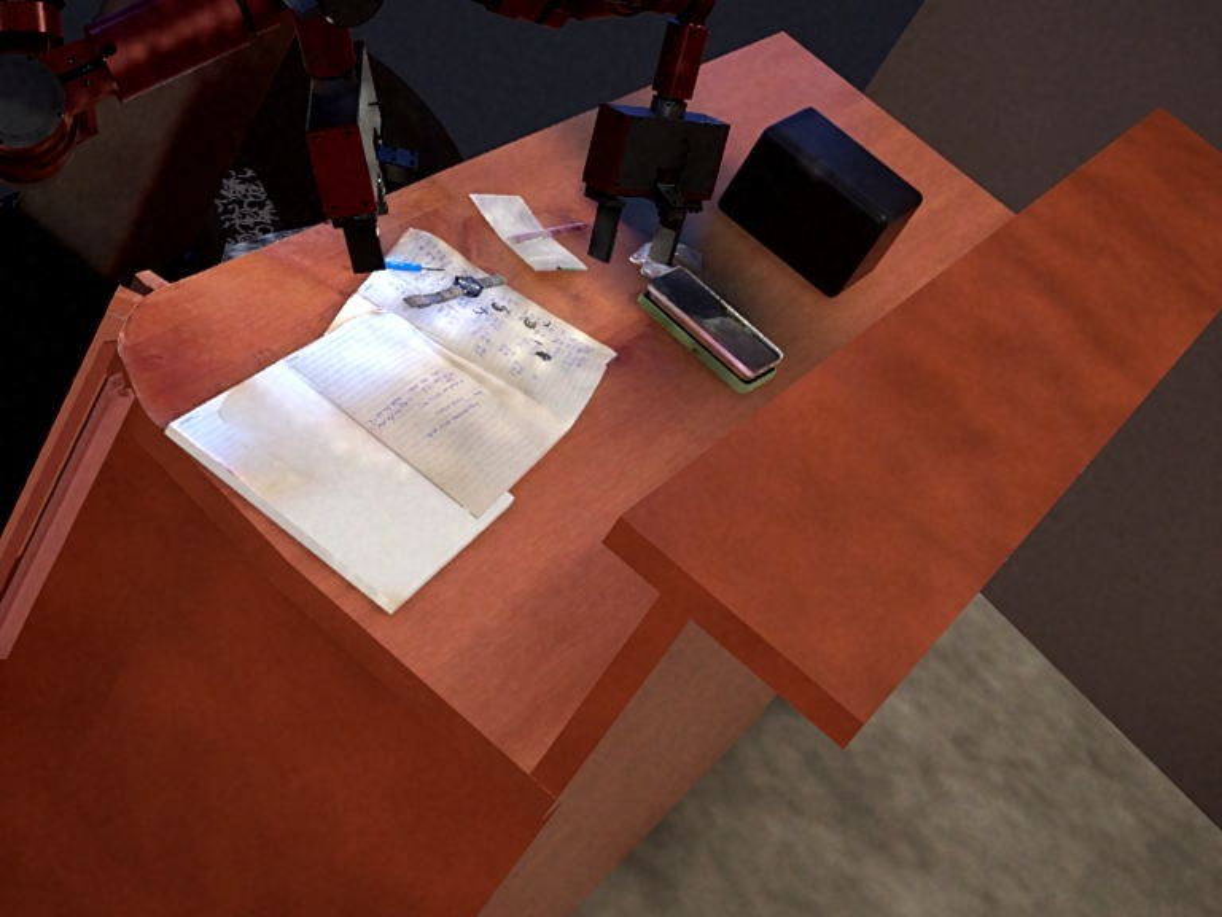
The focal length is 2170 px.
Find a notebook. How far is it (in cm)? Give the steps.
Position in the image: (256, 435)
Endpoints: (237, 383), (453, 556)
Apparent span = √((453 − 237)² + (556 − 383)²) = 277 px
True span ≈ 24.9 cm
Distance = focal length × true span ÷ apparent span = 2170 × 24.9 ÷ 277 = 195.1 cm
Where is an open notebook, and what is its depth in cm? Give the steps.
Position in the image: (396, 370)
Endpoints: (361, 288), (555, 443)
Apparent span = √((555 − 361)² + (443 − 288)²) = 248 px
True span ≈ 25.1 cm
Distance = focal length × true span ÷ apparent span = 2170 × 25.1 ÷ 248 = 219.6 cm
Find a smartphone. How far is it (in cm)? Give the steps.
Position in the image: (751, 357)
Endpoints: (661, 273), (768, 367)
Apparent span = √((768 − 661)² + (367 − 273)²) = 142 px
True span ≈ 16.1 cm
Distance = focal length × true span ÷ apparent span = 2170 × 16.1 ÷ 142 = 246.0 cm
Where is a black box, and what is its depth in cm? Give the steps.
Position in the image: (805, 212)
Endpoints: (752, 148), (886, 254)
Apparent span = √((886 − 752)² + (254 − 148)²) = 171 px
True span ≈ 21.8 cm
Distance = focal length × true span ÷ apparent span = 2170 × 21.8 ÷ 171 = 276.6 cm
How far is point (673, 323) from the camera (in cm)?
238.9
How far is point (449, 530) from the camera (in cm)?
193.1
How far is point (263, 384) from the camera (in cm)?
195.3
